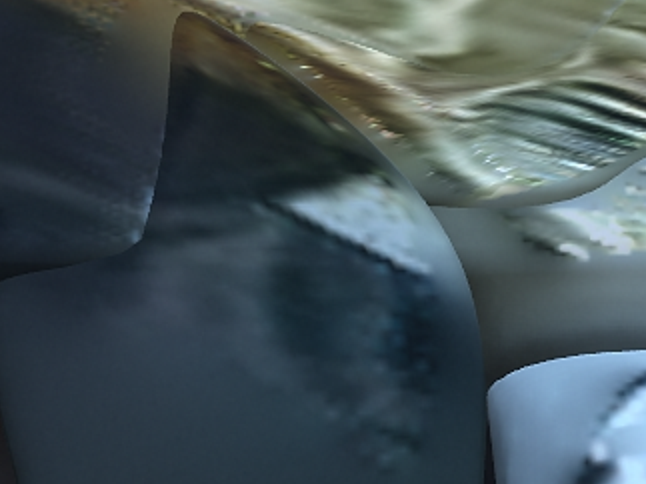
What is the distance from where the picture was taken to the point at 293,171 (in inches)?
27.70

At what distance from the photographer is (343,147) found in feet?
2.33

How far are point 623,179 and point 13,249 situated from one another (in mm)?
180

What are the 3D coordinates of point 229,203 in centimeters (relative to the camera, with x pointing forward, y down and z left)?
(69.4, -1.1, 2.7)

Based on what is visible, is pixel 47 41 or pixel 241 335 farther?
pixel 47 41

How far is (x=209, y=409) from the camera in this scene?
0.64 m

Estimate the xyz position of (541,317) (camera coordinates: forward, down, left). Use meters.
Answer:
(0.690, 0.022, -0.063)

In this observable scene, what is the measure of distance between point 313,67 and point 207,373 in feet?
0.45

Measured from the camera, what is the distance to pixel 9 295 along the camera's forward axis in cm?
67.0

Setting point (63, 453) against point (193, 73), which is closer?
point (63, 453)

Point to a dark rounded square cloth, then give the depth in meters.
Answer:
(273,291), 0.668 meters

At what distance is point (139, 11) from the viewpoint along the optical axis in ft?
2.47

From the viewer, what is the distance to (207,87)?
73.0 cm

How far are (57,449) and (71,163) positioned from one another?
99mm

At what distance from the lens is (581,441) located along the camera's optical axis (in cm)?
64.1

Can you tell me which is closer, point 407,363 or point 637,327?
point 407,363

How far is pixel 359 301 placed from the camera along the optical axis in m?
0.67

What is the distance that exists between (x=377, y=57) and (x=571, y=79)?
63mm
